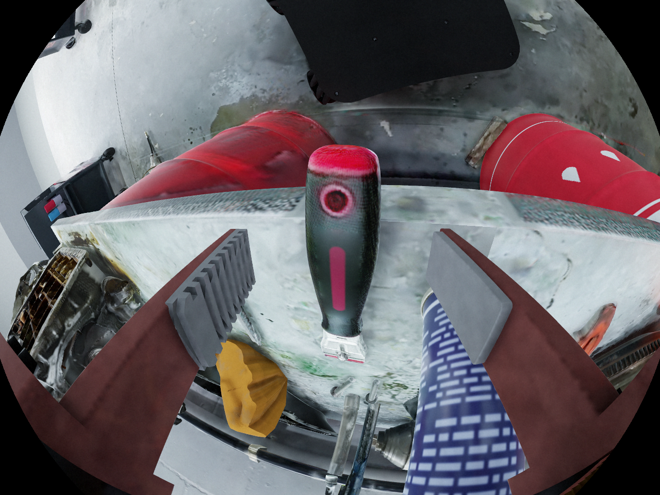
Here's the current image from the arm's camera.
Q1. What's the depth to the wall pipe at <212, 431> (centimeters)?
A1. 44.8

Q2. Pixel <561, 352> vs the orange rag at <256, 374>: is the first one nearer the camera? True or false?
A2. True

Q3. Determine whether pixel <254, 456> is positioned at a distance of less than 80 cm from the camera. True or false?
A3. True

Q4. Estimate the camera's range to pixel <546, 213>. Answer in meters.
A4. 0.092

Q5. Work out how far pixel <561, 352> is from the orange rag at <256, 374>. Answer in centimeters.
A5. 26.1

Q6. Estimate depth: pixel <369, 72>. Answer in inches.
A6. 19.0

